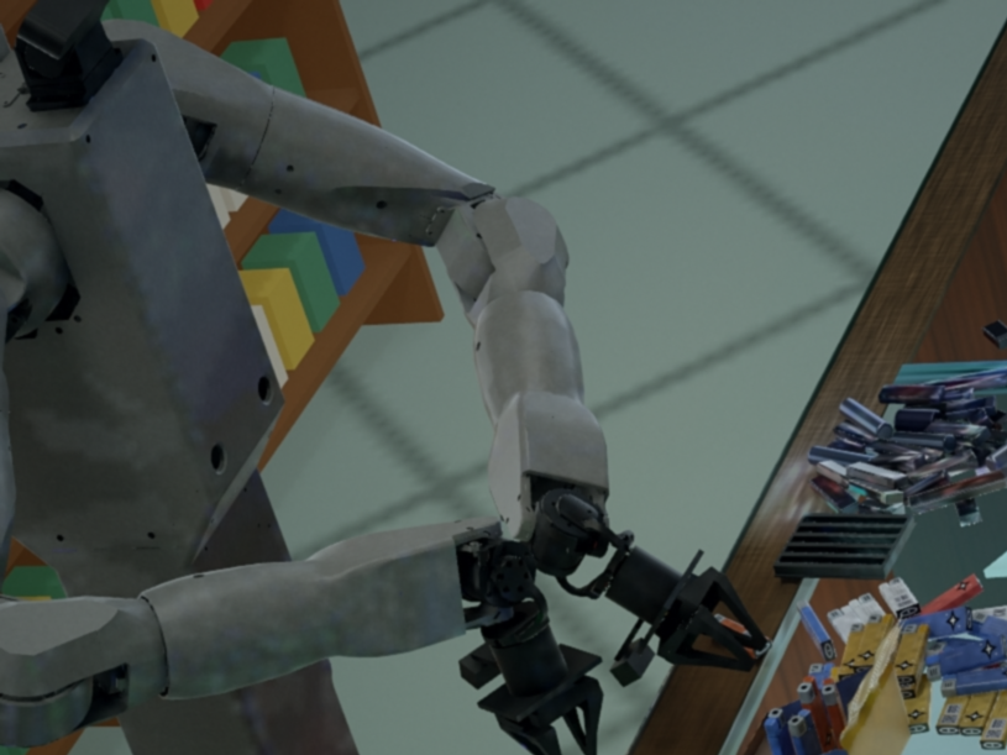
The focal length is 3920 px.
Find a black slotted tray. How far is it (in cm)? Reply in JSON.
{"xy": [863, 548], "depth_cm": 397.4}
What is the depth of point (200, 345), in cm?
379.1
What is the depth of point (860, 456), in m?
4.101
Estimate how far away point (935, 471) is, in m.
4.038
